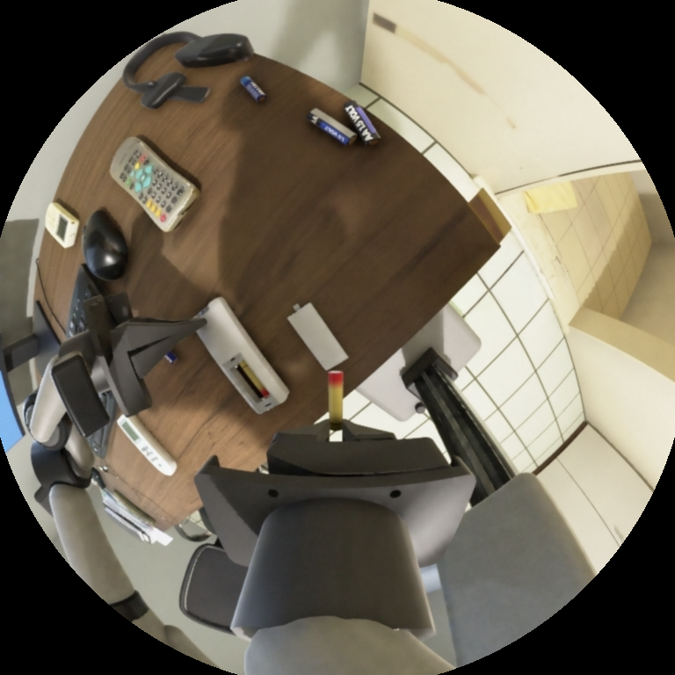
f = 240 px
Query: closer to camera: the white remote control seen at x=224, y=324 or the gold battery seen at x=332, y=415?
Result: gold battery
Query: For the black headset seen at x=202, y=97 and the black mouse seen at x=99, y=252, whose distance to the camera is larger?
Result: black mouse
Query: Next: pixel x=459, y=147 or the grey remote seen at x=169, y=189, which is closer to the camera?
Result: grey remote seen at x=169, y=189
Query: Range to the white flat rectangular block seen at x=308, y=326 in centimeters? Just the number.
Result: 22.4
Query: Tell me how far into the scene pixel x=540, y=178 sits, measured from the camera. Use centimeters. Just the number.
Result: 45.8
